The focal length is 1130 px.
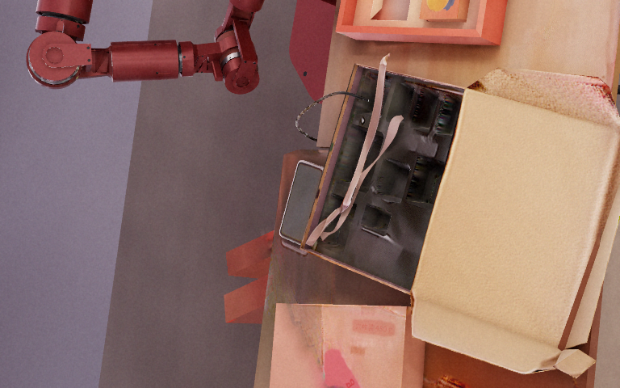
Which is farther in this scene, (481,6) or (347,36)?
(347,36)

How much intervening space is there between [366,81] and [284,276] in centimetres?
42.6

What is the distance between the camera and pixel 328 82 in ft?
7.177

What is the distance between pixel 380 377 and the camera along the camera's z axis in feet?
6.369

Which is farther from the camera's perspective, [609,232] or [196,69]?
[196,69]

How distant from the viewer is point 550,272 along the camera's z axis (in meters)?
1.801

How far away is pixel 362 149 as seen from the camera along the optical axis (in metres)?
2.065

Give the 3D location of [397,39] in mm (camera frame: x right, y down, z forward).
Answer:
(160, -282, 2064)

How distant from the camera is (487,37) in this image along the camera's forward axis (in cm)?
190.5

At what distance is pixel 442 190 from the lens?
1.869 metres

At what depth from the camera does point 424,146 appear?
6.334 ft

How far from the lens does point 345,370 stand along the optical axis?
6.544 feet

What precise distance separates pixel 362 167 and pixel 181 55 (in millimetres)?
400

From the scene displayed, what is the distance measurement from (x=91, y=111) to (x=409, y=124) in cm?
216.1

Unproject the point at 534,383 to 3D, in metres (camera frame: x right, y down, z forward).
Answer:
(0.360, 0.303, 1.813)

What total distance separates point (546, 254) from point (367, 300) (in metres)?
0.387

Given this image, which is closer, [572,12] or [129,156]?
[572,12]
